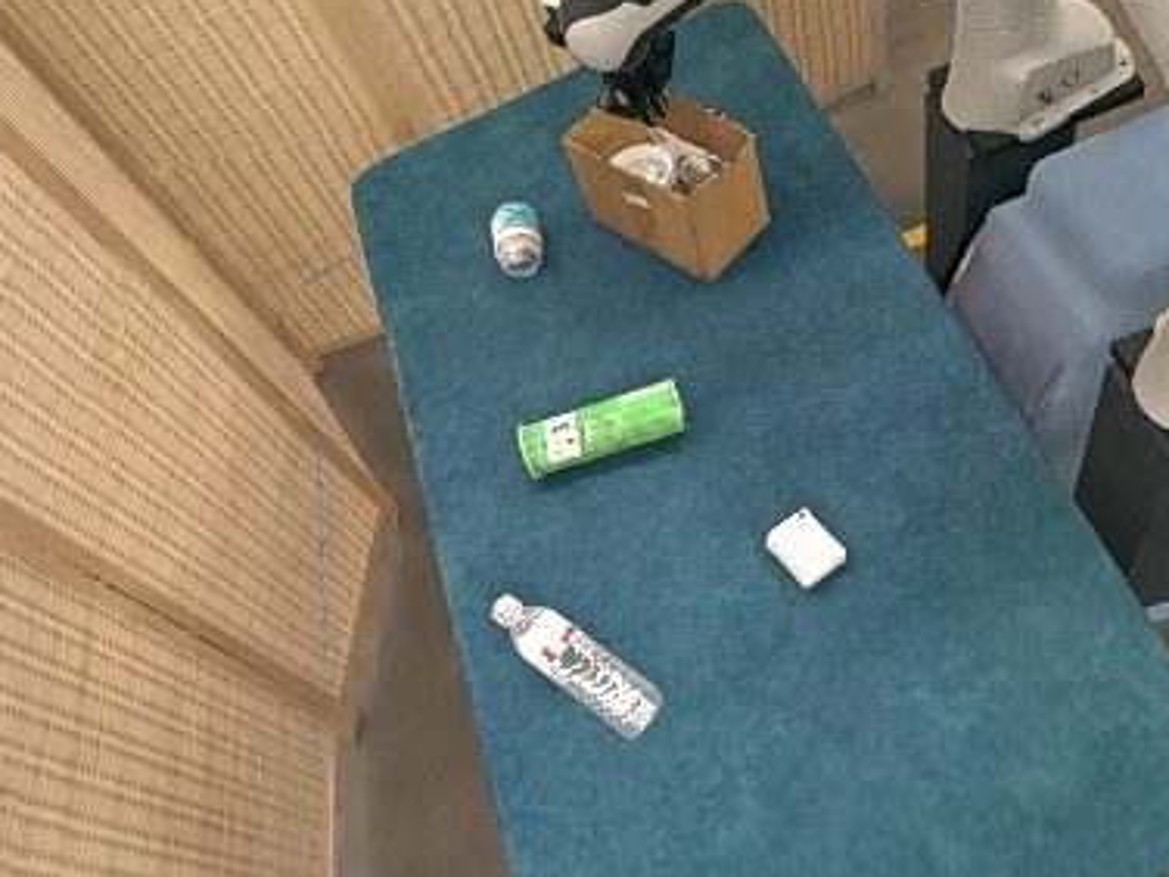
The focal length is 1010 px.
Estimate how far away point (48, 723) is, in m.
1.297
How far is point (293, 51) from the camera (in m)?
1.841
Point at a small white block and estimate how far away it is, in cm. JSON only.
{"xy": [809, 558], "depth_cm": 110.4}
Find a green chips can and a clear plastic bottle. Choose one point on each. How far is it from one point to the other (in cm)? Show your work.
Green chips can: at (558, 433), depth: about 124.0 cm
Clear plastic bottle: at (626, 695), depth: about 106.8 cm
Gap in the image plane: about 30.3 cm
Depth gap = 124.0 - 106.8 = 17.2 cm
Straight-line distance = sqrt(gap in the image plane^2 + depth gap^2) = sqrt(30.3^2 + 17.2^2) = 34.8 cm
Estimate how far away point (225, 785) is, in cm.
162.7
